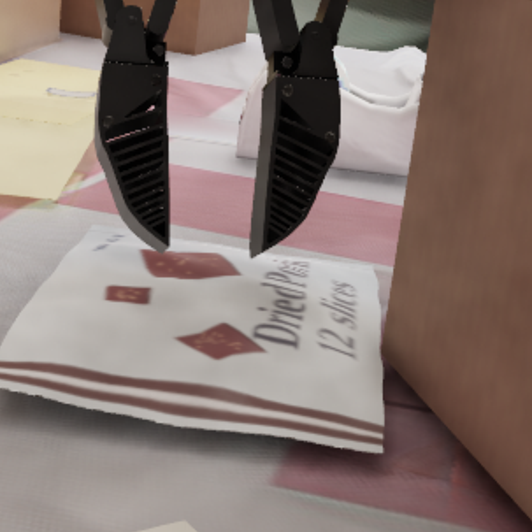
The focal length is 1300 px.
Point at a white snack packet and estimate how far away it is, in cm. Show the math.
Position in the image: (69, 341)
Edges: (24, 308), (382, 362)
Size in the image = √((382 − 24)² + (362 − 308)²) = 362 px
Physical size ≈ 12.4 cm
Distance = focal length × physical size / size in the image = 1300 × 12.4 / 362 = 44.5 cm
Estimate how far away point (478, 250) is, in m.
0.390
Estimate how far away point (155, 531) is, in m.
0.321
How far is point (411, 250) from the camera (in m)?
0.437
